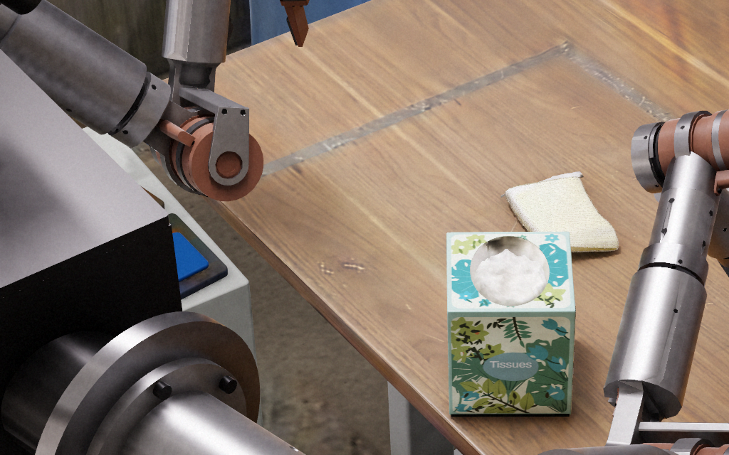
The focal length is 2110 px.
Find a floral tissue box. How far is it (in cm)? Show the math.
Position in the image: (522, 363)
Edge pixels: (511, 231), (511, 416)
Span in the image = 416 - 231 = 185 px
Real span ≈ 16.9 cm
Depth = focal length × real span / span in the image = 2110 × 16.9 / 185 = 192.8 cm
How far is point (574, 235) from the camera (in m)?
2.095
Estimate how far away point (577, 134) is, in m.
2.271
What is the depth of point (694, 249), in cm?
158.9
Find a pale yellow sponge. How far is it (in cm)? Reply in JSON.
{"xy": [574, 216], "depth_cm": 212.0}
